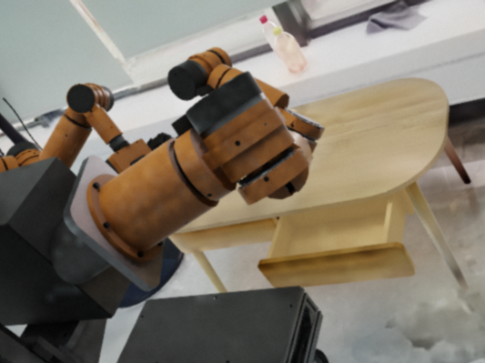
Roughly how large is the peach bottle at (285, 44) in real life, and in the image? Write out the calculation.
Actual span ≈ 20.0 cm
Endpoints: (274, 28), (302, 70)
Span in pixels = √((302 − 274)² + (70 − 28)²) = 50 px
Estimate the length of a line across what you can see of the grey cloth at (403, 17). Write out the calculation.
Actual span ≈ 23.5 cm
Endpoints: (367, 23), (427, 14)
Span in pixels = √((427 − 367)² + (23 − 14)²) = 61 px
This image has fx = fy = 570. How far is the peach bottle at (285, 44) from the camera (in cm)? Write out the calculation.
Distance from the camera = focal length × actual span / span in pixels = 570 × 20.0 / 50 = 228.0 cm
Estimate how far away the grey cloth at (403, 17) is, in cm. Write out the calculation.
Distance from the camera = focal length × actual span / span in pixels = 570 × 23.5 / 61 = 219.6 cm
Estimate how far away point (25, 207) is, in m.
0.93
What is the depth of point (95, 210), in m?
0.90
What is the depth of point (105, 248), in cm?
87.9
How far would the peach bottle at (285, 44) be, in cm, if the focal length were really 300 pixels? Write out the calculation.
Distance from the camera = focal length × actual span / span in pixels = 300 × 20.0 / 50 = 120.0 cm
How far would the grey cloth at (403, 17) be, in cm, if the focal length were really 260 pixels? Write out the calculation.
Distance from the camera = focal length × actual span / span in pixels = 260 × 23.5 / 61 = 100.2 cm
